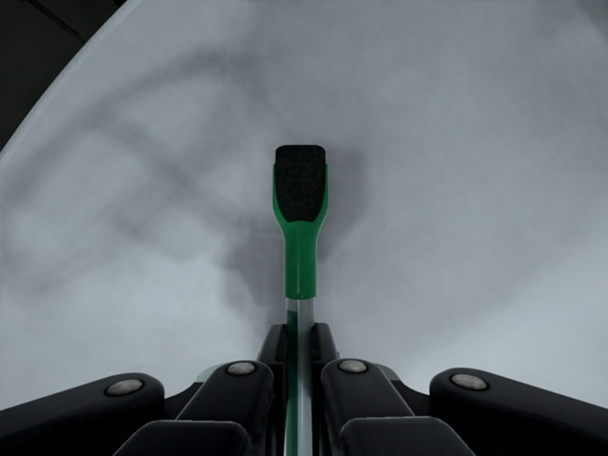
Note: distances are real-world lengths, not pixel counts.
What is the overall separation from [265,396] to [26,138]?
177 mm

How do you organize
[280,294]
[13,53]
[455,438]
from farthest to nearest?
1. [13,53]
2. [280,294]
3. [455,438]

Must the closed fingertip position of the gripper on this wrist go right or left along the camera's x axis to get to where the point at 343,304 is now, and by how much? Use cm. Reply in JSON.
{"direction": "right", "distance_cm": 2.0}

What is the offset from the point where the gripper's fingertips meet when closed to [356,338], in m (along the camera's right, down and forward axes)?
(0.026, 0.008, 0.034)

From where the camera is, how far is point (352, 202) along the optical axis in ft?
0.441

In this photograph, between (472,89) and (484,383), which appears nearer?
(484,383)

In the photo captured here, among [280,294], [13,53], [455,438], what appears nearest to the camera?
[455,438]

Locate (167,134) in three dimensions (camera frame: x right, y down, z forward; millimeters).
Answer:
(-68, -46, 138)

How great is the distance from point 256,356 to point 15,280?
12.1cm

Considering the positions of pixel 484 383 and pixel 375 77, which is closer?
pixel 484 383

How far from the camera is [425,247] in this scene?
132 mm

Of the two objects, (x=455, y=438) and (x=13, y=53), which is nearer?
(x=455, y=438)

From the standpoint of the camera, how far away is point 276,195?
88 millimetres

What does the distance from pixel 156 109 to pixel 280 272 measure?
4.01 inches

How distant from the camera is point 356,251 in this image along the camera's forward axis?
133 millimetres

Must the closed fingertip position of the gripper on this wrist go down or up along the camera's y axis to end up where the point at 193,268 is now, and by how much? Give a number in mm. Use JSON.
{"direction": "up", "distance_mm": 24}

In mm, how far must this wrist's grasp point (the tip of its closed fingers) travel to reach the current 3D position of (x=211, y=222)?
74

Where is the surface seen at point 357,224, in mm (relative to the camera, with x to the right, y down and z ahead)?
(26, -1, 134)

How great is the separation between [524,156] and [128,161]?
0.193 m

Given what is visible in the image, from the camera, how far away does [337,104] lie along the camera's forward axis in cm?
13.8

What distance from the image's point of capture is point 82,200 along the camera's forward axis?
0.136 m

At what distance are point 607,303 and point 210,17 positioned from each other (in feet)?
0.775

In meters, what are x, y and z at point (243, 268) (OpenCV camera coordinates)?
(-0.029, 0.019, 0.133)

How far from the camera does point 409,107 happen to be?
0.138 meters

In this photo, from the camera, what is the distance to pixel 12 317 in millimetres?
133

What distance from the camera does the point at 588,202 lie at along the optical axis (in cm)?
13.3

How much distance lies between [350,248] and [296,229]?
52mm
